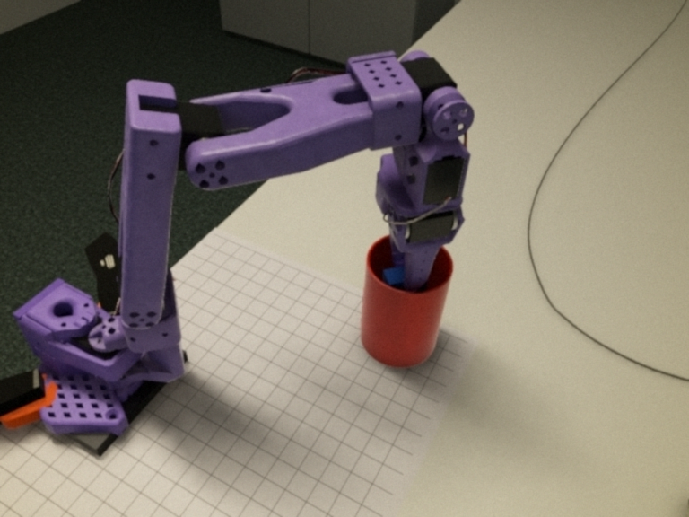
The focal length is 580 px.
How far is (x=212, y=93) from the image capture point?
2.248 metres

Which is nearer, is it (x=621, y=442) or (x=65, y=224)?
(x=621, y=442)

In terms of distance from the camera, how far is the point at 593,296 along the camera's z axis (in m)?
0.554

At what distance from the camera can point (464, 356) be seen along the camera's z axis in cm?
49.9

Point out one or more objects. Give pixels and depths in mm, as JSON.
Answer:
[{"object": "clamp", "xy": [20, 407], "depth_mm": 421}]

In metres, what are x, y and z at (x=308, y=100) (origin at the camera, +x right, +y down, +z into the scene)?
(-0.020, -0.089, 0.325)

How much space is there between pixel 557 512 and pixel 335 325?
0.744 feet

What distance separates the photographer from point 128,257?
12.69 inches

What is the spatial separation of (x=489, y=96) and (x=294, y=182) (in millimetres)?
339

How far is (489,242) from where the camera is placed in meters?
0.604

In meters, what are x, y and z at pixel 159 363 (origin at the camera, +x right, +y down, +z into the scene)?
(-0.139, 0.079, 0.435)

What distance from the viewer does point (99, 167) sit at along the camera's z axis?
6.194ft

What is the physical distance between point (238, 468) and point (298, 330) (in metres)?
0.133

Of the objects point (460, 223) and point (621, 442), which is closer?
point (460, 223)

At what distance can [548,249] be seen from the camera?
600 mm

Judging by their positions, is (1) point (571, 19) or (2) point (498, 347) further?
(1) point (571, 19)

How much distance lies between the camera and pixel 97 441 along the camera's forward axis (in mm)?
420

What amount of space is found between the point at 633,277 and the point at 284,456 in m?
0.384
